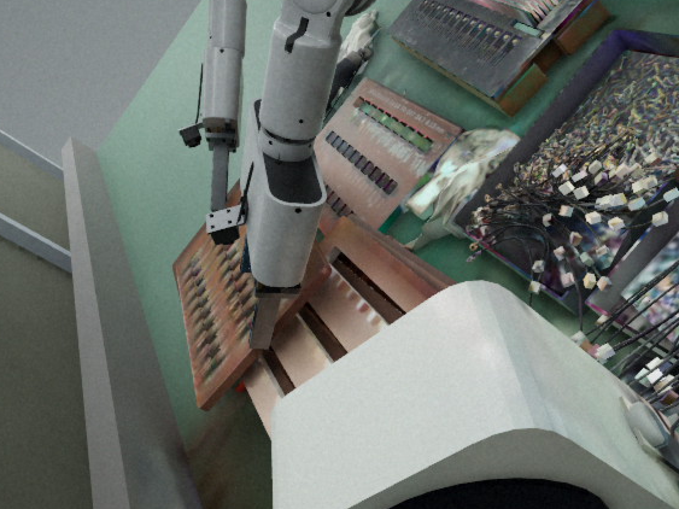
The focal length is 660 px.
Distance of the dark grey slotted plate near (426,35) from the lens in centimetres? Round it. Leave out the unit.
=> 87
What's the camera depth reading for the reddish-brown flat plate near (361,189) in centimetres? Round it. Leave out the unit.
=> 84
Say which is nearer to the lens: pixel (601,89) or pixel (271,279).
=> pixel (271,279)
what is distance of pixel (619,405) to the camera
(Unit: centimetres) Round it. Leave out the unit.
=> 32
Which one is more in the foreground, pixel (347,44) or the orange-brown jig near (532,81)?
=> orange-brown jig near (532,81)
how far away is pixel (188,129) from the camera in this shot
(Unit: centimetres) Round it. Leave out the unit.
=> 87
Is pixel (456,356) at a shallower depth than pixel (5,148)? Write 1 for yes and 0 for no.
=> 1
